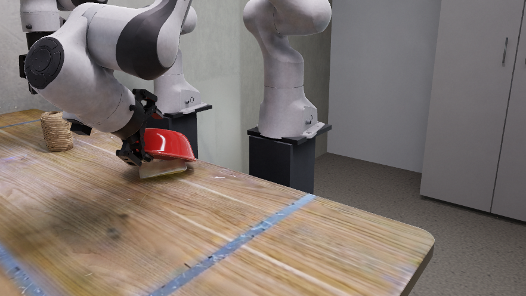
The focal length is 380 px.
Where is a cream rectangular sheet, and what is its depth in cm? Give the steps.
Pixel: (147, 169)
Opposite edges: (139, 170), (185, 165)
Apparent size = sqrt((185 - 139)**2 + (170 - 165)**2) = 46 px
Physical size ~ 10.2 cm
Depth = focal length * physical size / apparent size = 380 * 10.2 / 46 = 84.3 cm
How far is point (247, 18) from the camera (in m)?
1.061
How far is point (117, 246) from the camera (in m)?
0.563
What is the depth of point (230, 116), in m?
2.472
